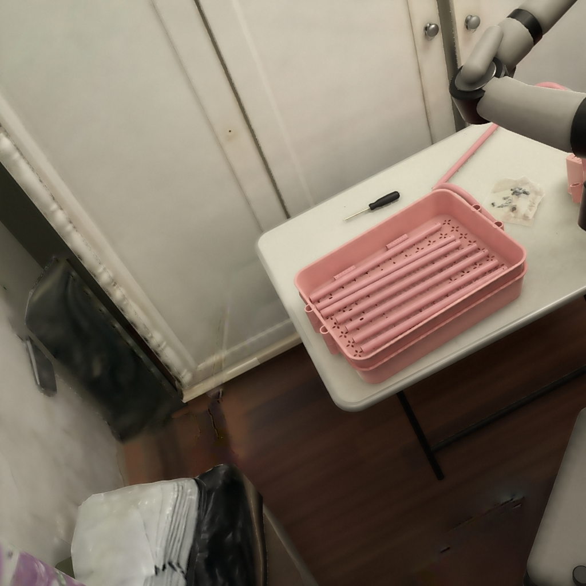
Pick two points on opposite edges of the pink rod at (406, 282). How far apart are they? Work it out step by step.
Physical size ≈ 33.5 cm
Opposite edges: (336, 321), (476, 245)
Apparent size = √((476 - 336)² + (321 - 245)²) = 159 px
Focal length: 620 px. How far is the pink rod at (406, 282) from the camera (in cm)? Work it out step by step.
Depth = focal length · physical size / apparent size = 620 · 33.5 / 159 = 130.6 cm
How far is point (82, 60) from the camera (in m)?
1.35
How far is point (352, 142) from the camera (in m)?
1.72
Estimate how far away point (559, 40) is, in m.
1.72
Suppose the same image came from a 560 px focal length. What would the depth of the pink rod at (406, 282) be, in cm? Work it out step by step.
Depth = focal length · physical size / apparent size = 560 · 33.5 / 159 = 118.0 cm
